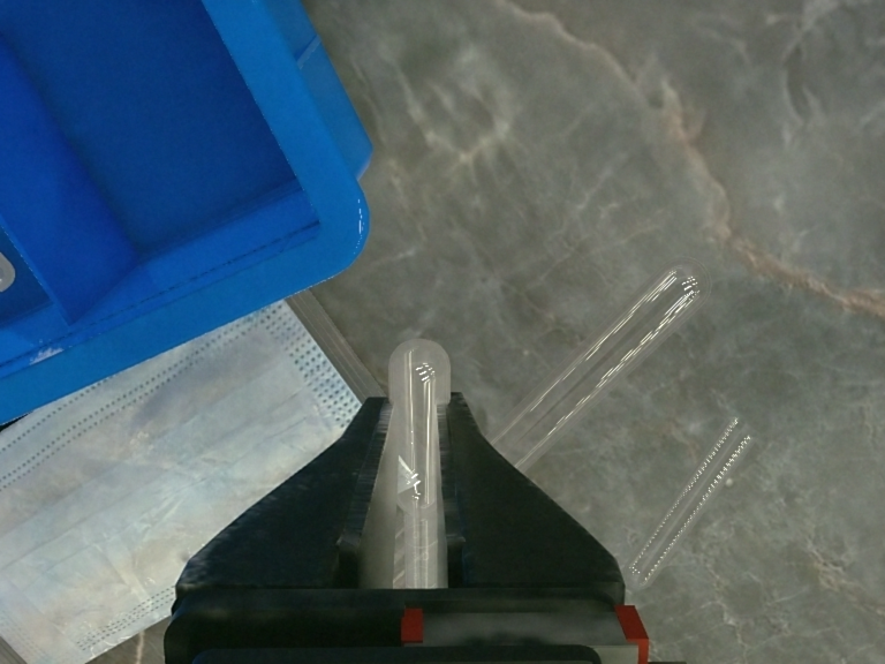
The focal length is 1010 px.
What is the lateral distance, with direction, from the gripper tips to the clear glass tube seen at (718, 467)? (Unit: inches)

3.9 inches right.

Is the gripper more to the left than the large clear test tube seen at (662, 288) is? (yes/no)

Yes.

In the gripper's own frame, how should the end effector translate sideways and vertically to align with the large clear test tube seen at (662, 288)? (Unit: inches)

2.9 inches right, 0.5 inches up.

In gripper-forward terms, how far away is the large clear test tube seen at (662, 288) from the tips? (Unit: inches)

4.2 inches.

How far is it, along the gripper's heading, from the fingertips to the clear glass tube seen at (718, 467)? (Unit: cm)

12.0 centimeters.

